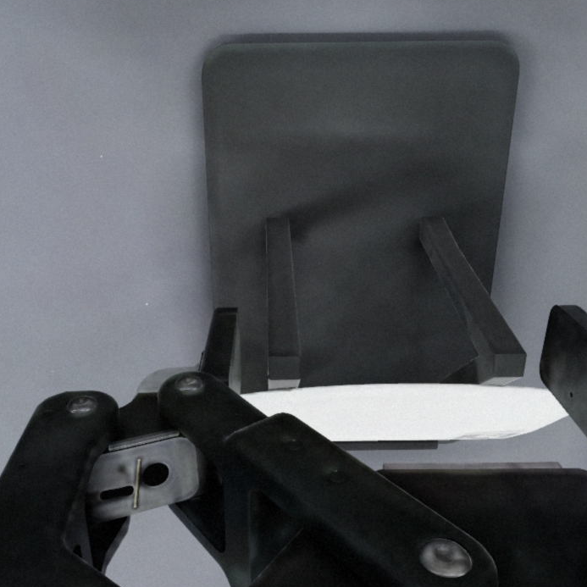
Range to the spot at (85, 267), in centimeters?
roughly 22.2 cm
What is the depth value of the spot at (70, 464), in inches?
roughly 3.6 in
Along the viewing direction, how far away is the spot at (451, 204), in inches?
roughly 8.4 in
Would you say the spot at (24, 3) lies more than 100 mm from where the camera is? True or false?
true
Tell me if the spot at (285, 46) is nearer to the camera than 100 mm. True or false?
false
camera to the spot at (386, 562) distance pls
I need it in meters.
roughly 0.070 m
